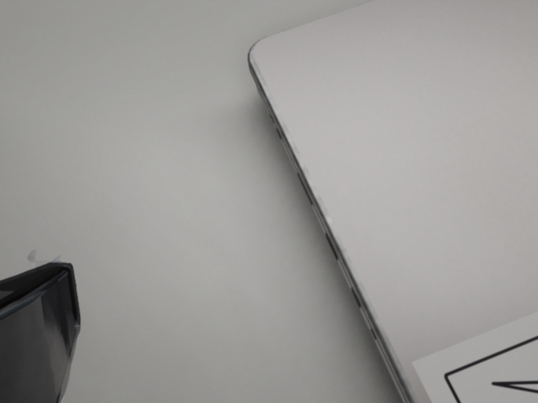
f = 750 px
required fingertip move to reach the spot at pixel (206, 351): Left: 4.3 cm, down: 6.7 cm and forward: 9.6 cm.
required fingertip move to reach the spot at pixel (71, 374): Left: 8.4 cm, down: 7.3 cm and forward: 9.2 cm.
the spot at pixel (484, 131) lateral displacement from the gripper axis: Right: 4.6 cm.
